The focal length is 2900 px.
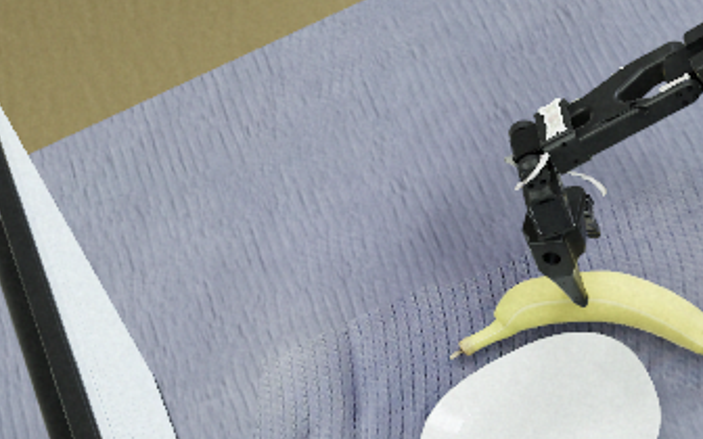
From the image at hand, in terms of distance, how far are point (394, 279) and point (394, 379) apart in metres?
0.13

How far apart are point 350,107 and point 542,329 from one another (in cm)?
40.5

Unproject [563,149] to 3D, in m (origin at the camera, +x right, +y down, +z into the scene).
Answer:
(0.167, -0.055, 2.282)

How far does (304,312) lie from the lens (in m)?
2.59

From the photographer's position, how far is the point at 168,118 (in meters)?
2.87

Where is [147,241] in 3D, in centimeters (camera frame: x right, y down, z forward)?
(-19.3, 2.1, 273.6)

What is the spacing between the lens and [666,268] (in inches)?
97.16

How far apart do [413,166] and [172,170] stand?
0.26m

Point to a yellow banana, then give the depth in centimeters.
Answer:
(522, 314), 244.8 centimeters

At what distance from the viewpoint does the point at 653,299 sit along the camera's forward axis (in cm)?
239.3

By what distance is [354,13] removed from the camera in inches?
113.53

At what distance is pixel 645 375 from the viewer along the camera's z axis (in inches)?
92.88

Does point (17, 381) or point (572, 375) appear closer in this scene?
point (572, 375)

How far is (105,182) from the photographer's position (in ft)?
9.27

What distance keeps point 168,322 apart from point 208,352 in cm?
6.6

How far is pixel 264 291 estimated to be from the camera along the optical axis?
262.6 cm
